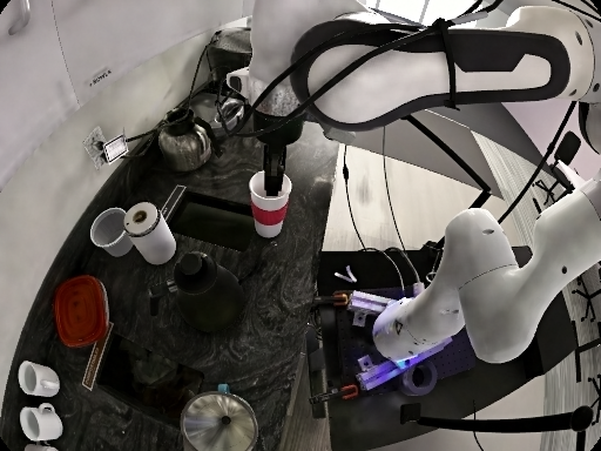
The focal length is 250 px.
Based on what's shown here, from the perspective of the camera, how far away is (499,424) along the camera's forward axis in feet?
0.80

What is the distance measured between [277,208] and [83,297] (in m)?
0.50

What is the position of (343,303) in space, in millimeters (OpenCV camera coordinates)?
(117, 214, 665)

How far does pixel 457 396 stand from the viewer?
53.8 centimetres

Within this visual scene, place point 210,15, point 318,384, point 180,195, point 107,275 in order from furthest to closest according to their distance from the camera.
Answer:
point 318,384 > point 180,195 > point 107,275 > point 210,15

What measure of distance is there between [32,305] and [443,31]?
31.93 inches

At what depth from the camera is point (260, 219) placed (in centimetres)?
56.9

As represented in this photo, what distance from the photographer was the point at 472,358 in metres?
0.60

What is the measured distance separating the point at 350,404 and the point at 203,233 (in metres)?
0.86

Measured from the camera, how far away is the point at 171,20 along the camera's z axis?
0.23 metres

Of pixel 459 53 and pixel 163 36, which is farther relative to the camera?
pixel 163 36

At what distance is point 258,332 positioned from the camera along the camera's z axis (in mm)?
500

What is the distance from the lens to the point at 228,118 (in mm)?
850

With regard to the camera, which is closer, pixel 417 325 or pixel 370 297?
pixel 417 325

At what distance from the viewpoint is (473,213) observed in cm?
33.5

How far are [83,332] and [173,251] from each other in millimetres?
301

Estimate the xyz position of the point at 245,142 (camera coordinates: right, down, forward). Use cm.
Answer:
(-19.4, -29.4, 85.2)
